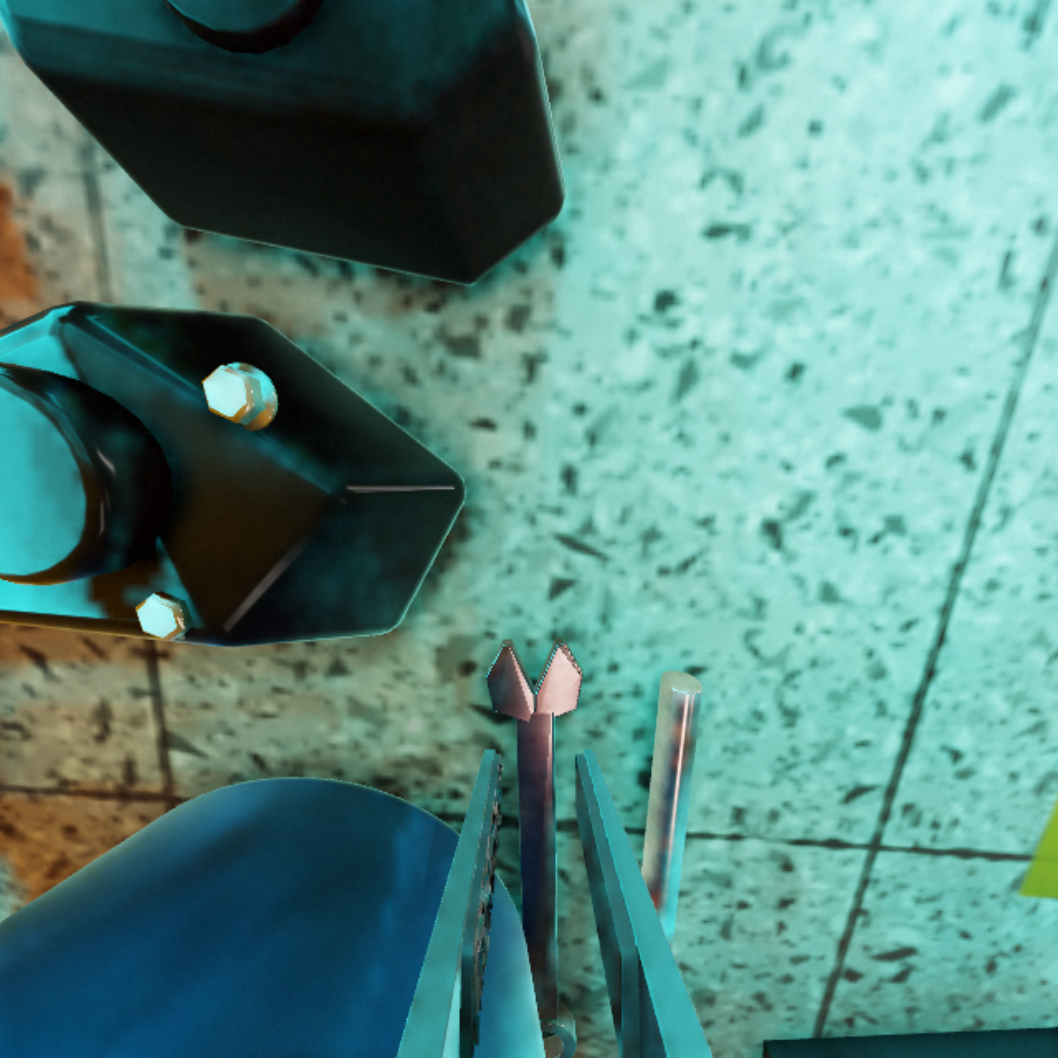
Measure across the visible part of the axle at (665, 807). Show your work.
Real size: about 1.4 cm
Edges: (648, 806), (687, 810)
Apparent size = sqrt((687 - 648)^2 + (810 - 806)^2) = 39 px
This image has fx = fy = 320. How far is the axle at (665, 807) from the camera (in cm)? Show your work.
Distance from the camera = focal length * real size / apparent size = 320 * 1.4 / 39 = 11.5 cm
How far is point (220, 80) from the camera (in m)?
0.061
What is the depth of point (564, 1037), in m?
0.147
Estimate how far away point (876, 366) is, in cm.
10.7
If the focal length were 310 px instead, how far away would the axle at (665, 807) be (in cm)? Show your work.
Distance from the camera = focal length * real size / apparent size = 310 * 1.4 / 39 = 11.1 cm
